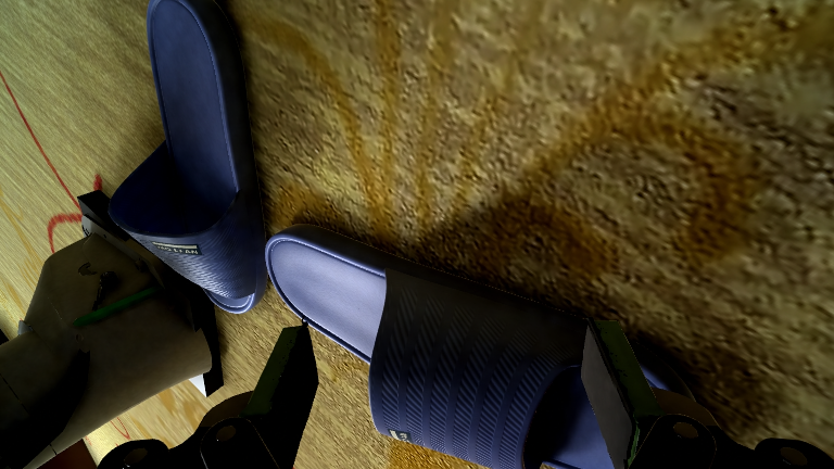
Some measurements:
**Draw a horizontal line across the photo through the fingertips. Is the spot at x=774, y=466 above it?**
No

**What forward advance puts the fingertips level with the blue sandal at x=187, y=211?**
Roughly 8.1 inches

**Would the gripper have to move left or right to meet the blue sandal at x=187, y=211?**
Left

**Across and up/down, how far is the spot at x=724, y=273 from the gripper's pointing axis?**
Right 3.8 inches, then up 0.5 inches

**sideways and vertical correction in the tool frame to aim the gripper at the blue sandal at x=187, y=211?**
Left 8.1 inches, then down 2.1 inches

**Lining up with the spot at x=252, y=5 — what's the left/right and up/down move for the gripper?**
Left 4.1 inches, then up 3.8 inches

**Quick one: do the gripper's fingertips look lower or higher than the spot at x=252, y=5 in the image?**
Lower

